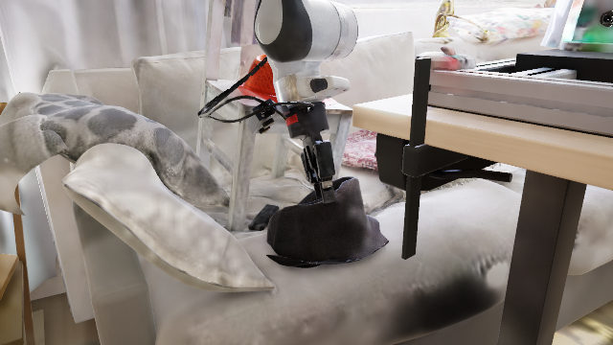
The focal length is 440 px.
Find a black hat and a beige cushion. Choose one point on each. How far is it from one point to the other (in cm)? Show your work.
Black hat: pixel (294, 234), depth ≈ 77.3 cm
Beige cushion: pixel (146, 210), depth ≈ 61.1 cm
Difference across the image ≈ 21.1 cm
Depth difference = 77.3 - 61.1 = 16.2 cm
Distance = sqrt(difference across the image^2 + depth difference^2) = sqrt(21.1^2 + 16.2^2) = 26.6 cm
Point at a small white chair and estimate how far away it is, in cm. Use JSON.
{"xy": [238, 168], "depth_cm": 90.1}
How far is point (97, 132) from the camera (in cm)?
78.2
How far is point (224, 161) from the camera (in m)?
0.99
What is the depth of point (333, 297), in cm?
73.5
